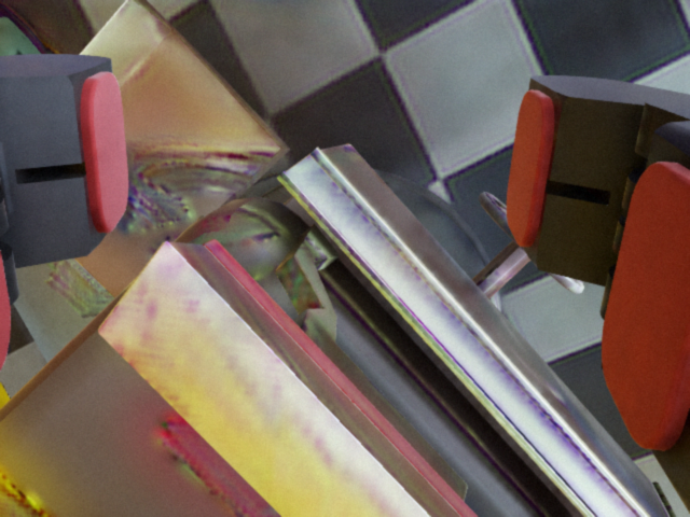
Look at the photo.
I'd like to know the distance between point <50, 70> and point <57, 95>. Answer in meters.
I'd say 0.010 m.

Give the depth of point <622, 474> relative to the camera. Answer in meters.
It's roughly 0.514 m from the lens.

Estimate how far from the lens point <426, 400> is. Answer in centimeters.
Looks like 46.5 cm.

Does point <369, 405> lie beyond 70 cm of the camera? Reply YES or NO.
NO.

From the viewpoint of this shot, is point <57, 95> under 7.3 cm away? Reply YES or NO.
NO.

